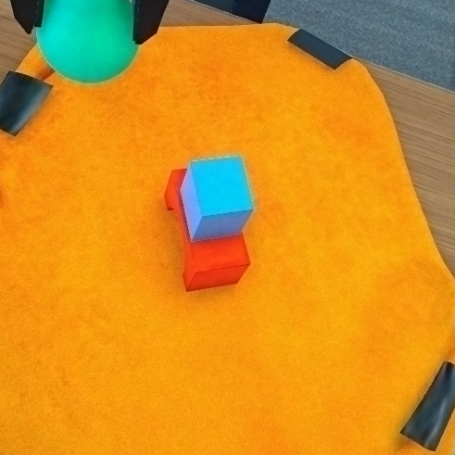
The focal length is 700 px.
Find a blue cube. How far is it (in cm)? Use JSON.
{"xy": [216, 192], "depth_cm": 32.9}
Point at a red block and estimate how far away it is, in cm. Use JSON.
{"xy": [203, 257], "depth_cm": 34.5}
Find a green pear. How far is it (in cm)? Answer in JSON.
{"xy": [81, 40], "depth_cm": 26.7}
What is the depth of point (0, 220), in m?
0.363
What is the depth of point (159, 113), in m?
0.413
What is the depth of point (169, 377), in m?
0.344
